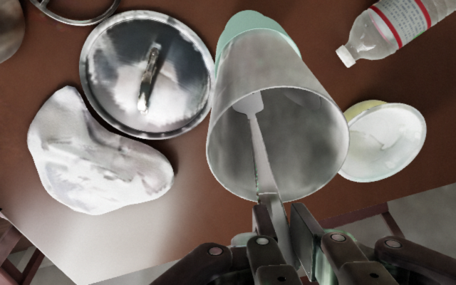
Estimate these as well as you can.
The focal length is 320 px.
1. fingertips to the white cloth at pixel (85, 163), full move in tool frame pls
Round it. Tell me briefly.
Move 23cm to the left, 6cm down and 33cm forward.
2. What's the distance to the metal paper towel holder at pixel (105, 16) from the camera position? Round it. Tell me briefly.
Looks like 40cm.
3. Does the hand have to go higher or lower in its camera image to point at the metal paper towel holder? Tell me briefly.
Up, in its own frame.
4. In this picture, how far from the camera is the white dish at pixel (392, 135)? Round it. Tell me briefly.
About 49cm from the camera.
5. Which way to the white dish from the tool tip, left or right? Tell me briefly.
Right, as far as I can tell.
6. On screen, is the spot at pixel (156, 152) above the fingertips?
Yes.
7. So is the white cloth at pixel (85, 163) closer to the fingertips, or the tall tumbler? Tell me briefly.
Go with the tall tumbler.
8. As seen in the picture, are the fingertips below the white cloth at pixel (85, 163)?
Yes.
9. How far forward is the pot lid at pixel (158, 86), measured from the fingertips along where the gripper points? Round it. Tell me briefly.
Estimated 31cm.
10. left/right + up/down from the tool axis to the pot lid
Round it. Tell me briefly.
11cm to the left and 6cm up.
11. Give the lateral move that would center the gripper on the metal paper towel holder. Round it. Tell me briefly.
I'd say 17cm to the left.
